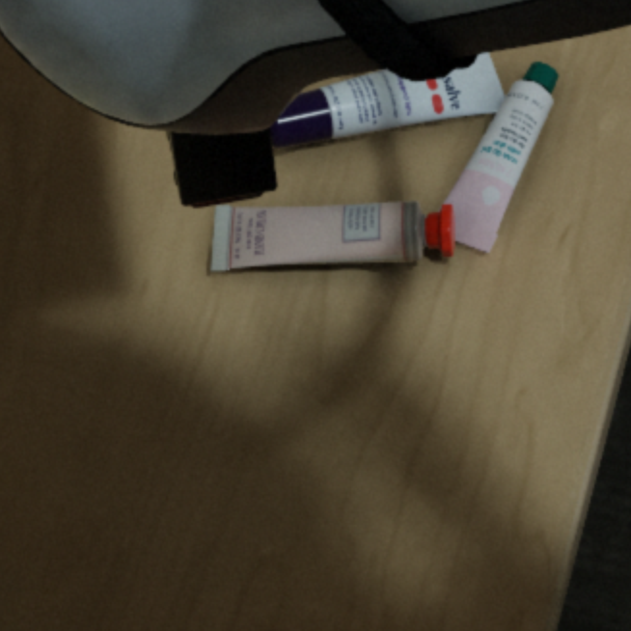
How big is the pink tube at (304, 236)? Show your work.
True size ≈ 7.2 cm
Endpoints: (212, 238), (424, 234)
Apparent size = √((424 - 212)² + (238 - 234)²) = 212 px
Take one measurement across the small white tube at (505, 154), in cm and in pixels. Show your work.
True size ≈ 1.8 cm
Endpoints: (478, 143), (526, 163)
Apparent size = √((526 - 478)² + (163 - 143)²) = 52 px
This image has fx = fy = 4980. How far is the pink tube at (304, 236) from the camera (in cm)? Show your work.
Distance from the camera = focal length × true size / apparent size = 4980 × 7.2 / 212 = 169.1 cm
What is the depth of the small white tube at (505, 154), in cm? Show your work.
Distance from the camera = focal length × true size / apparent size = 4980 × 1.8 / 52 = 172.4 cm
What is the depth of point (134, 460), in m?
1.62
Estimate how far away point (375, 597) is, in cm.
159.4
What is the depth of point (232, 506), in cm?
161.1
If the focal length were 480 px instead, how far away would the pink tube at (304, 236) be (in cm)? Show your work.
Distance from the camera = focal length × true size / apparent size = 480 × 7.2 / 212 = 16.3 cm
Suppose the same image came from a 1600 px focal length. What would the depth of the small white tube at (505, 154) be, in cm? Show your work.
Distance from the camera = focal length × true size / apparent size = 1600 × 1.8 / 52 = 55.4 cm
